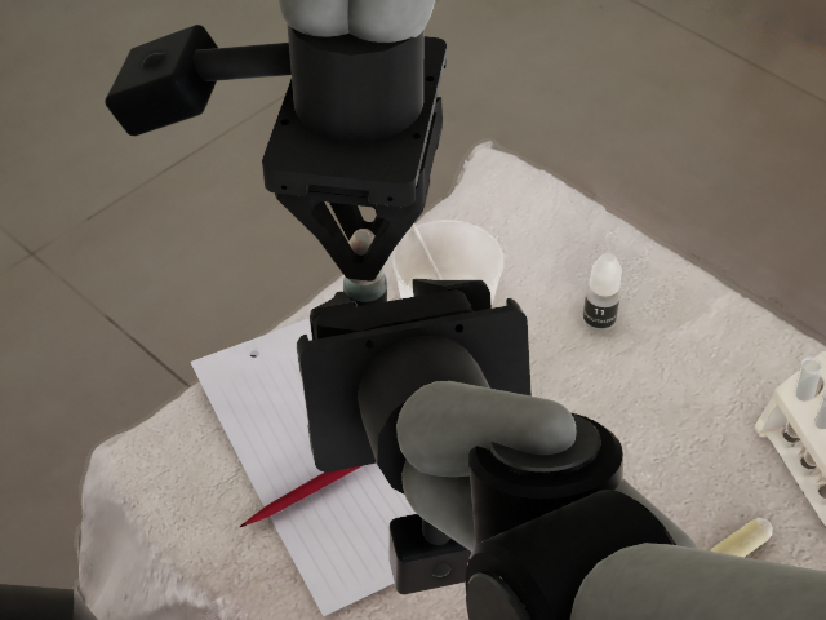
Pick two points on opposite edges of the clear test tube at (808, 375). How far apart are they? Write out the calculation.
Physical size ≈ 2.8 cm
Opposite edges: (802, 401), (813, 357)
Size in the image = √((813 - 802)² + (401 - 357)²) = 45 px
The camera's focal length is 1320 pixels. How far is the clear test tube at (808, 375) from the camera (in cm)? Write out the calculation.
Depth = focal length × physical size / size in the image = 1320 × 2.8 / 45 = 82.1 cm
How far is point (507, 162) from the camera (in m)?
0.97
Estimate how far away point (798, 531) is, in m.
0.76
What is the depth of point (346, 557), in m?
0.74
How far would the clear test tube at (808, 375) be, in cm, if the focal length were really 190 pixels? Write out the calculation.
Depth = focal length × physical size / size in the image = 190 × 2.8 / 45 = 11.8 cm
